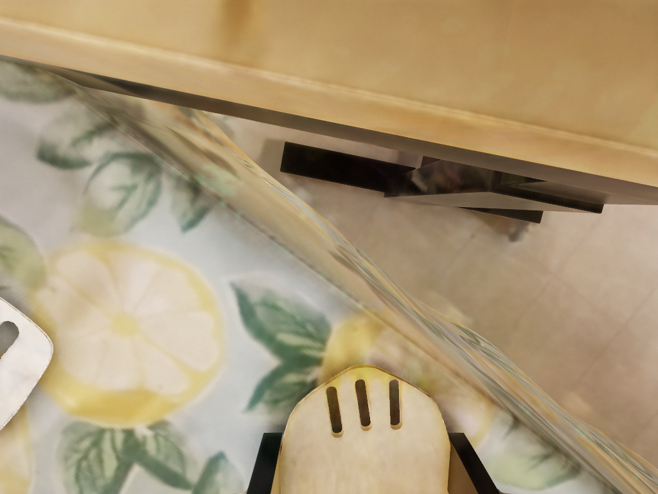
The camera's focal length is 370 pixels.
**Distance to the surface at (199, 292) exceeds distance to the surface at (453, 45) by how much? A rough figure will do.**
Measured from the camera, the surface at (199, 292) sits behind the surface at (453, 45) by 0.07 metres.

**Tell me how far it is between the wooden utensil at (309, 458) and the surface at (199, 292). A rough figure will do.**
The vector from the wooden utensil at (309, 458) to the surface at (199, 292) has a length of 0.07 metres.

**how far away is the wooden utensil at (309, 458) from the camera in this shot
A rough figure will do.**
The depth of the wooden utensil at (309, 458) is 0.13 metres.

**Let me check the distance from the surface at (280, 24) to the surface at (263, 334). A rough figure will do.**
Going straight from the surface at (280, 24) to the surface at (263, 334) covers 0.11 metres.

